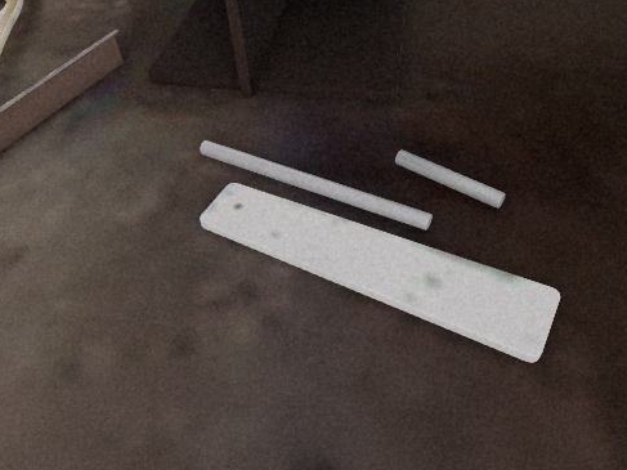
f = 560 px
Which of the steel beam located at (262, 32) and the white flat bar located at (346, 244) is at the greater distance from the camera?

the steel beam

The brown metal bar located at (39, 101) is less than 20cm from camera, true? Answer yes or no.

no

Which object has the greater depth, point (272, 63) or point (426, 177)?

point (272, 63)

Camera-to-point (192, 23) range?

49.8cm

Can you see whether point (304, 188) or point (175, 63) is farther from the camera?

point (175, 63)

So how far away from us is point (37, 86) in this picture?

40.5cm

